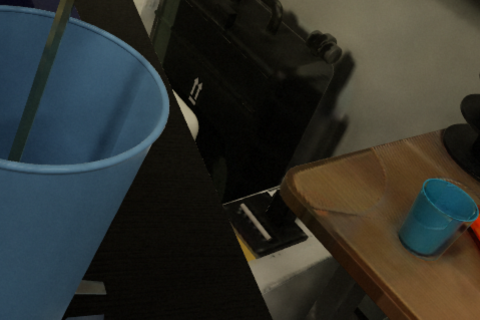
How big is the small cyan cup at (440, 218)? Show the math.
Real size ≈ 11.1 cm
Opposite edges: (419, 258), (457, 186)
Size in the image = √((457 - 419)² + (258 - 186)²) = 81 px
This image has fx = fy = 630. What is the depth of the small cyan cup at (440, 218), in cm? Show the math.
Depth = focal length · real size / size in the image = 630 · 11.1 / 81 = 86.3 cm
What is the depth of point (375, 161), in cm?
99.2
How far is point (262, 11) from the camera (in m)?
1.598
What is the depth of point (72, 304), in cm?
29.8
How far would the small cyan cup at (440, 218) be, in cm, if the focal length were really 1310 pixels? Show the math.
Depth = focal length · real size / size in the image = 1310 · 11.1 / 81 = 179.5 cm
